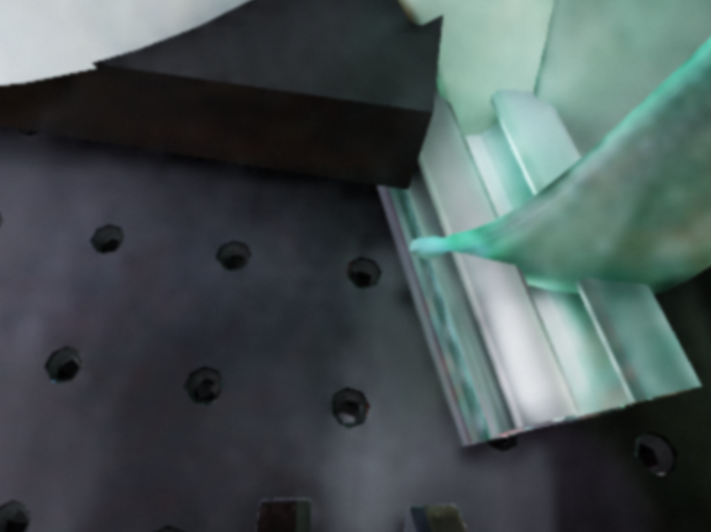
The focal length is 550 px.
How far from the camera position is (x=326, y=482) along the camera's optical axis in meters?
0.090

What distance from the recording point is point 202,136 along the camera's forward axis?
8.5 cm

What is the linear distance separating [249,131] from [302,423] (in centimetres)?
4.9

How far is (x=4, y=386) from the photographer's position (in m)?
0.091

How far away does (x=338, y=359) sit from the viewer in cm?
9.9

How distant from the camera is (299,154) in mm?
87

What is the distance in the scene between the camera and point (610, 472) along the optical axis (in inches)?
3.77

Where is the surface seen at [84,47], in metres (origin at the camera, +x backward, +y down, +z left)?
(-0.071, -0.030, 0.038)

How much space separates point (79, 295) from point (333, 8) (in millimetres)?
68

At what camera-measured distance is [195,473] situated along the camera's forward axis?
8.8cm

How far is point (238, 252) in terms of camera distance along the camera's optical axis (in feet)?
0.354

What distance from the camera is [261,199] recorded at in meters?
0.111

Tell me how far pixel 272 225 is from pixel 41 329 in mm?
47

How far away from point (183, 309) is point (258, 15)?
53 millimetres

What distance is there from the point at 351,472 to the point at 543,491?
31 millimetres

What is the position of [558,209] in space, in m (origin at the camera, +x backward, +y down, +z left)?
(-0.070, -0.007, -0.024)

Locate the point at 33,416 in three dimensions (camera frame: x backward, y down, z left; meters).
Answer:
(-0.089, 0.026, 0.056)
